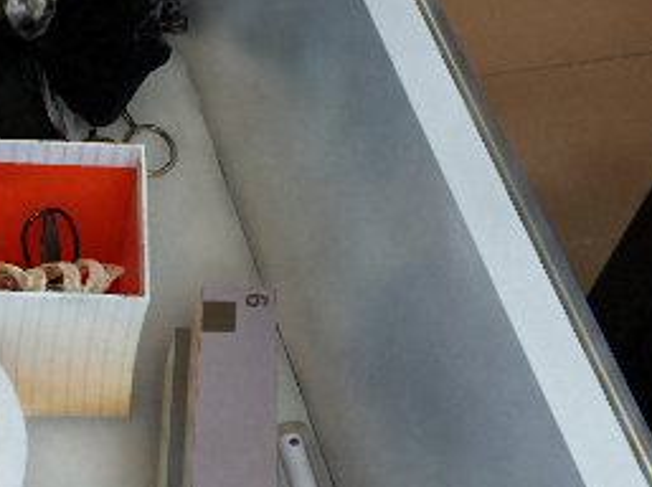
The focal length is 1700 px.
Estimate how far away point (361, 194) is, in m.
0.617
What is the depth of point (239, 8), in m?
0.726
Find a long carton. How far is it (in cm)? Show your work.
Location: (242, 341)
Edge pixels: (187, 394), (276, 394)
Size in pixels = 276 - 187 = 89 px
True size ~ 3.3 cm
Depth = focal length * true size / size in pixels = 1700 * 3.3 / 89 = 63.0 cm
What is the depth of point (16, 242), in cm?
71.5
